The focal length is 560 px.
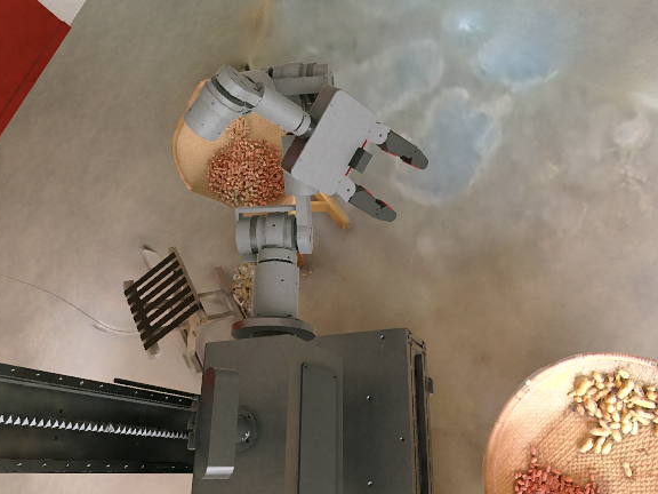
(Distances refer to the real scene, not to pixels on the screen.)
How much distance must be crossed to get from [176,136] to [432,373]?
1.144 m

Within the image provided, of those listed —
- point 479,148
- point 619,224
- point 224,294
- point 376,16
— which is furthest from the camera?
point 376,16

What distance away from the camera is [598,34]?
185.4 centimetres

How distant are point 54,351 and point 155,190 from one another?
79.7 centimetres

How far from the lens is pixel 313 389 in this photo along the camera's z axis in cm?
103.6

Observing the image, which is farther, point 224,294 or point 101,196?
point 101,196

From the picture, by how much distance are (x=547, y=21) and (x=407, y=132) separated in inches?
24.61

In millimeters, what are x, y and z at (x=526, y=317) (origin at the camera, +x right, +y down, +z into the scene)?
(584, 208, 1631)

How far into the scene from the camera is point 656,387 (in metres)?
1.110

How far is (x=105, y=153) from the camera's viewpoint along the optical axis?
8.880 feet

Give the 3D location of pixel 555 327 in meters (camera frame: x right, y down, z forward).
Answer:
(0.654, 0.232, 1.586)

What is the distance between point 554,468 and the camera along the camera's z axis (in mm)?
1162

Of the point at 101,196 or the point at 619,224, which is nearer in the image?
the point at 619,224

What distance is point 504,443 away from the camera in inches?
46.57

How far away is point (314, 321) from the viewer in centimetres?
191.9

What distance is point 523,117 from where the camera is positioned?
1862 millimetres

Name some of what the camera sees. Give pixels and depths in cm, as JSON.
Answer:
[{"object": "woven winnowing tray", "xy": [193, 153], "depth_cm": 193.0}, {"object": "stool", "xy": [197, 309], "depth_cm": 177.6}]

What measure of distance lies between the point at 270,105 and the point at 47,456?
0.635m
